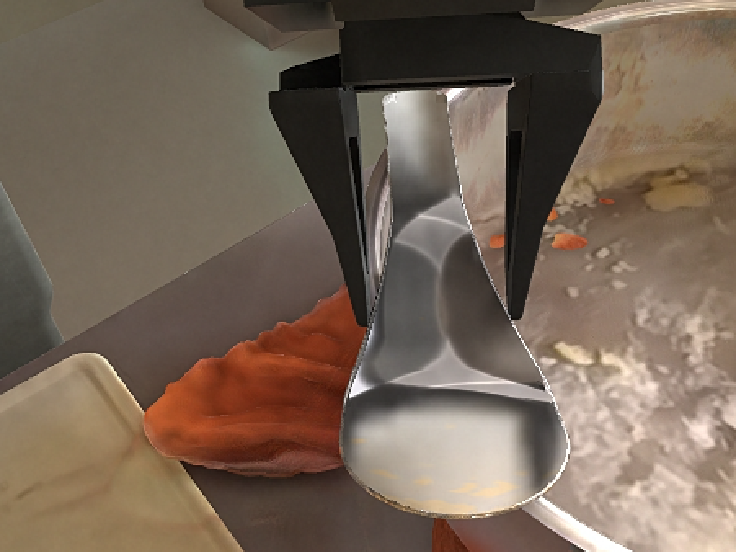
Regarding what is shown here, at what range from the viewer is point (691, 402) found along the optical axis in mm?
374

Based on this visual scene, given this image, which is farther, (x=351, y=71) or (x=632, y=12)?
(x=632, y=12)

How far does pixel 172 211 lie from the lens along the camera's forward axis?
2007mm

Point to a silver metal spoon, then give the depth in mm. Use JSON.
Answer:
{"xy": [423, 376], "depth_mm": 267}

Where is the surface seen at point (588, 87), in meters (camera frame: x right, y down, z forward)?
(0.059, -0.051, 0.234)

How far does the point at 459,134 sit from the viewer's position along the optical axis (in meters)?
0.407

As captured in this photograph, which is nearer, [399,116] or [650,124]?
[399,116]

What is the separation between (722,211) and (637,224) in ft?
0.147

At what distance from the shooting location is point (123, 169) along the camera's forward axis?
2.141 m

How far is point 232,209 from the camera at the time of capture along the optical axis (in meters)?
1.990

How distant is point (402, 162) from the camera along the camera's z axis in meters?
0.329

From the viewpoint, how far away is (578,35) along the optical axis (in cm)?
23.4

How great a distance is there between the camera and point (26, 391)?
413mm

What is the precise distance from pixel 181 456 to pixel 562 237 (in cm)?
22.0

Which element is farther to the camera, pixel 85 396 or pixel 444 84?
pixel 85 396

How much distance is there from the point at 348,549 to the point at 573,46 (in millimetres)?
212

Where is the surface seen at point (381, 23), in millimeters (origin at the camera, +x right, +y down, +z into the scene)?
(4, -68, 235)

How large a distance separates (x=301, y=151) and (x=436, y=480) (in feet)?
0.320
